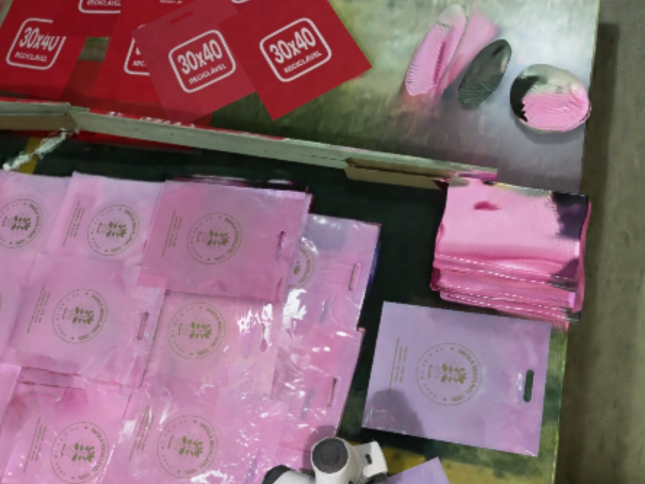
the pink plastic bag @ 222,244 z distance from camera	2.54 metres
pixel 321,369 vs pixel 623,455 nearer camera	pixel 321,369
larger camera distance pixel 469,291 or pixel 116,54	pixel 116,54
distance from pixel 321,369 to the pink plastic bag @ 222,244	0.45 metres
